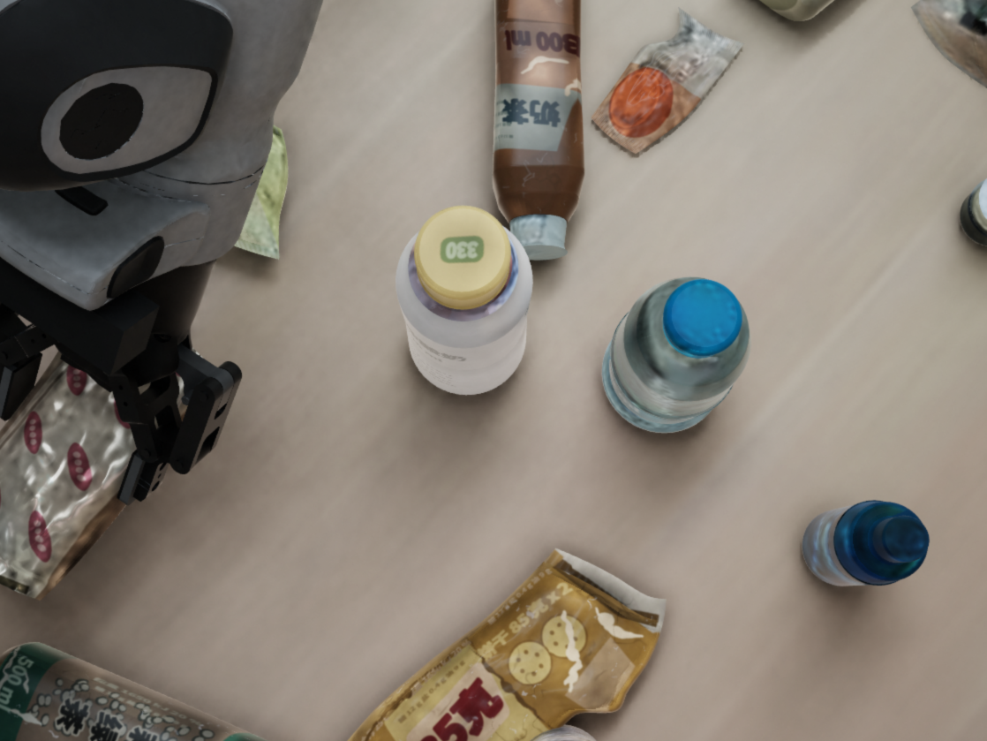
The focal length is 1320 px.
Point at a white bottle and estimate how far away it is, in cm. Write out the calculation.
Pixel: (451, 335)
Endpoints: (403, 315), (528, 307)
Span in pixels = √((528 − 403)² + (315 − 307)²) = 125 px
Physical span ≈ 5.9 cm
Distance from the camera = focal length × physical span ÷ span in pixels = 1320 × 5.9 ÷ 125 = 62.3 cm
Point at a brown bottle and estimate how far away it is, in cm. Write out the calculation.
Pixel: (525, 144)
Endpoints: (495, 83), (581, 83)
Span in pixels = 581 − 495 = 86 px
Physical span ≈ 4.9 cm
Distance from the camera = focal length × physical span ÷ span in pixels = 1320 × 4.9 ÷ 86 = 75.2 cm
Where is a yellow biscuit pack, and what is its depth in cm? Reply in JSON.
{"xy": [563, 655], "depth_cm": 69.8}
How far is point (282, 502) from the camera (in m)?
0.758
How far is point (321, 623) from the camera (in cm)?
74.4
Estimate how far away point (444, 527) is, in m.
0.750
